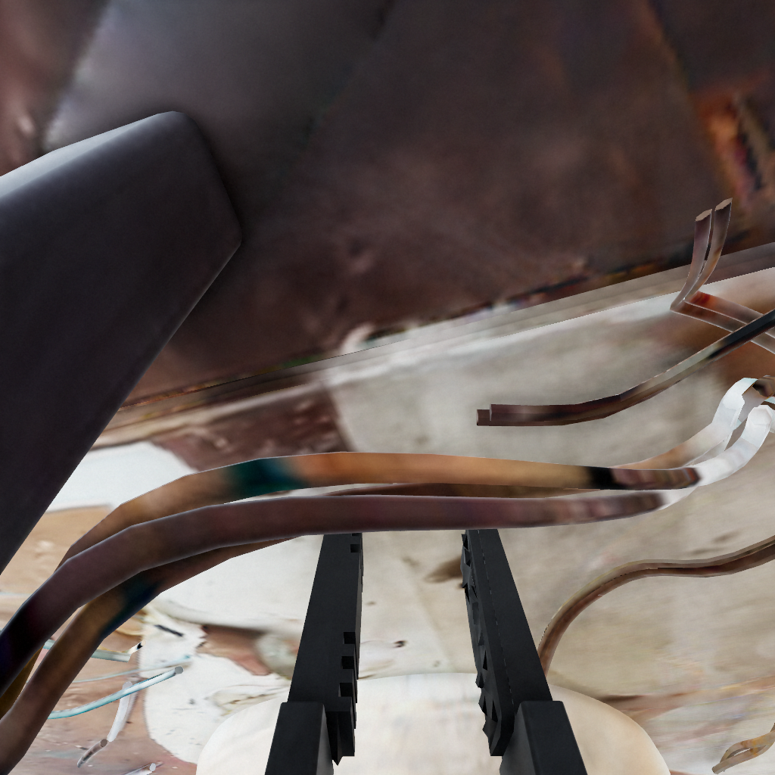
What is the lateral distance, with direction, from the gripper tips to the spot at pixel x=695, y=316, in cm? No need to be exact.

Right by 5 centimetres.

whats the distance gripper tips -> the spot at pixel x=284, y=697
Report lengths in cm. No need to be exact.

~11 centimetres.

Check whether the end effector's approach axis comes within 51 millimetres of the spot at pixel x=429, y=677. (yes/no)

No.

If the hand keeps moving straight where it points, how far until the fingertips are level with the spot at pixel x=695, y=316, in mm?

~7 millimetres.

